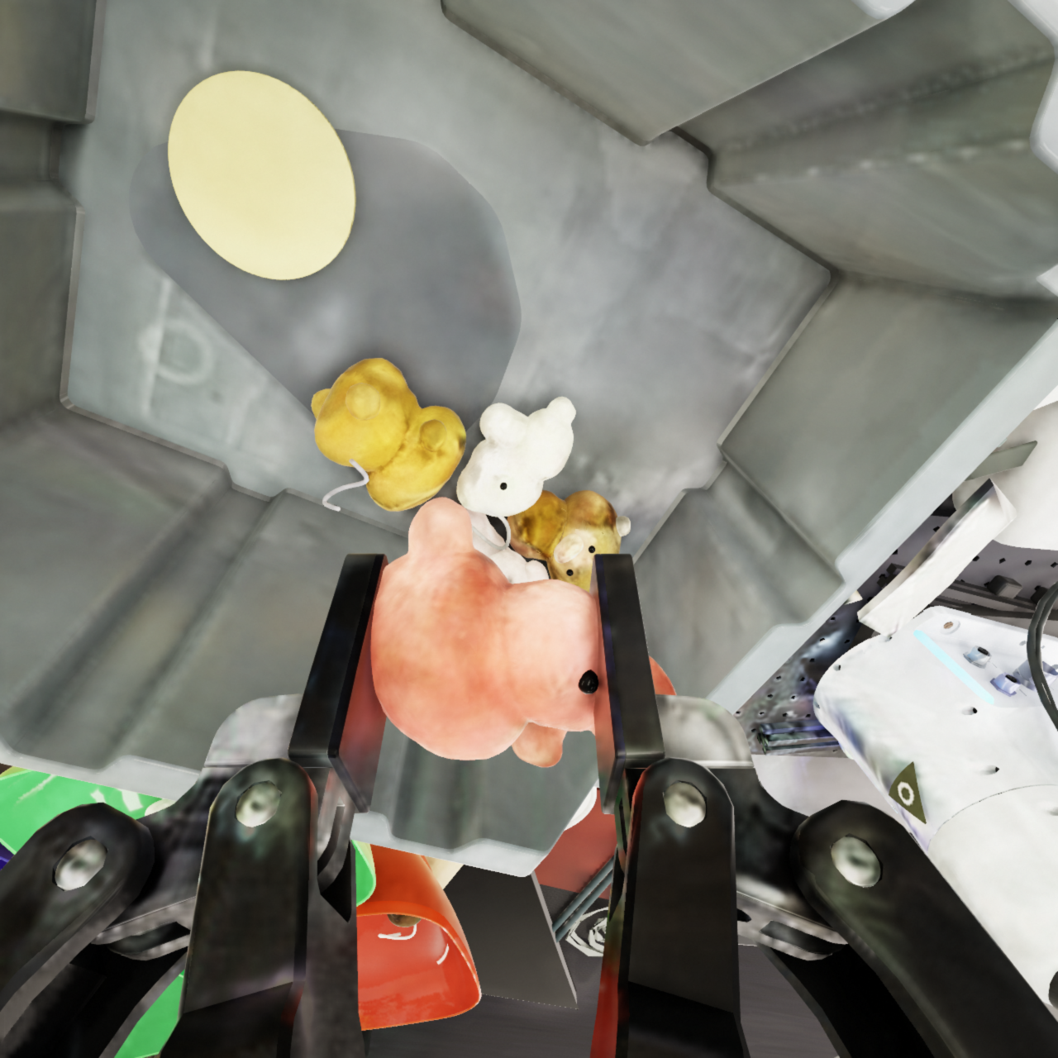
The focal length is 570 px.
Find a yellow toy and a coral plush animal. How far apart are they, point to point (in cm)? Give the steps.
Yellow toy: at (401, 432), depth ≈ 25.8 cm
Coral plush animal: at (435, 647), depth ≈ 8.7 cm
Gap in the image plane ≈ 7.5 cm
Depth gap = 25.8 − 8.7 = 17.1 cm
Total distance = √(gap in the image plane² + depth gap²) = √(7.5² + 17.1²) = 18.7 cm
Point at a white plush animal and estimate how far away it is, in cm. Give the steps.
Position in the image: (521, 471)
Opposite edges: (472, 452), (547, 479)
Apparent size = √((547 − 472)² + (479 − 452)²) = 80 px
Physical size ≈ 3.8 cm
Distance from the camera = focal length × physical size ÷ apparent size = 570 × 3.8 ÷ 80 = 27.1 cm
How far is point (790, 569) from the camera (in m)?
0.243
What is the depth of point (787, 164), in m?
0.179
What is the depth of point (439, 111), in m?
0.222
